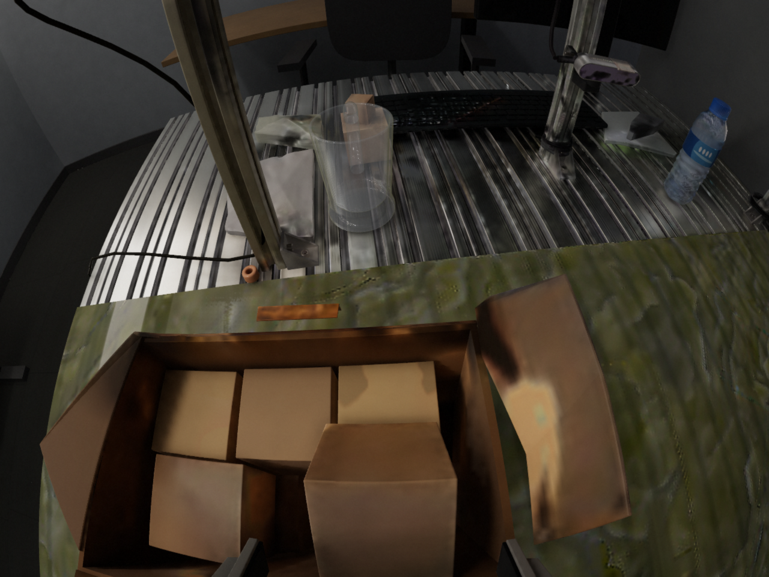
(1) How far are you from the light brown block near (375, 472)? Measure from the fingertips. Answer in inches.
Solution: approximately 1.2 in
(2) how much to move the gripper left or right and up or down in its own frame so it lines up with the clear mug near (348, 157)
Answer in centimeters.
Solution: 3.3 cm left and 21.7 cm up
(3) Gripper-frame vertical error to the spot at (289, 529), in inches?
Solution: 2.3 in down
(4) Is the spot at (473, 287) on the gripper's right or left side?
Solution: right
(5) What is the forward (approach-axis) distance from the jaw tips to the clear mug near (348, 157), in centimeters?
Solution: approximately 21.4 cm
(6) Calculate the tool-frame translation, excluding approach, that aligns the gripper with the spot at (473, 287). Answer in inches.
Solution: 3.6 in right and 3.7 in up
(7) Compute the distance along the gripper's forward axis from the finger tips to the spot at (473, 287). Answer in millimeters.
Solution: approximately 250 mm
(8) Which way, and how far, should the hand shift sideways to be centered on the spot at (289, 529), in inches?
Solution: 2.4 in left
